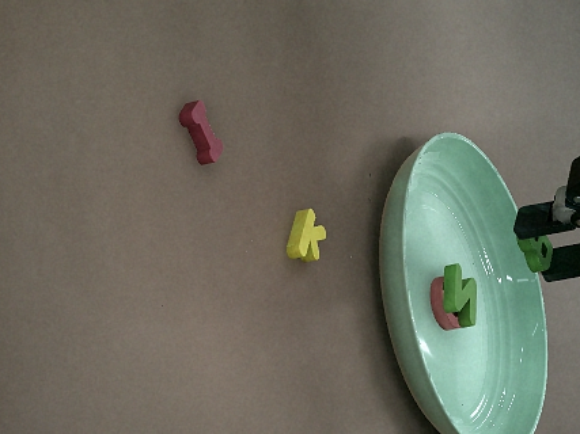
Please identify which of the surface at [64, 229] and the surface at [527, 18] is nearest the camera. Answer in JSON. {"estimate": "surface at [64, 229]"}
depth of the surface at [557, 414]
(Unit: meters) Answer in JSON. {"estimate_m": 1.84}
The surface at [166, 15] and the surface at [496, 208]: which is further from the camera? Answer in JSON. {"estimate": "surface at [496, 208]"}
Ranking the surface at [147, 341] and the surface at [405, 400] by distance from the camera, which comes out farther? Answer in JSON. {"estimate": "surface at [405, 400]"}
